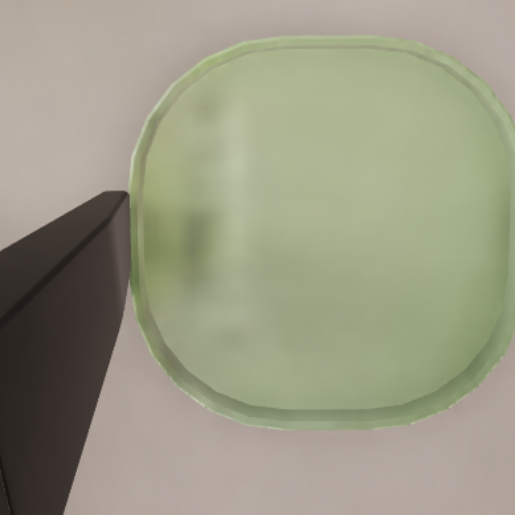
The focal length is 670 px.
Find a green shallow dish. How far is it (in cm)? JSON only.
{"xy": [327, 311], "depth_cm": 11.5}
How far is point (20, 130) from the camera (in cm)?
15.2
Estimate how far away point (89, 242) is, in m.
0.087
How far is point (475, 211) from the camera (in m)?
0.113
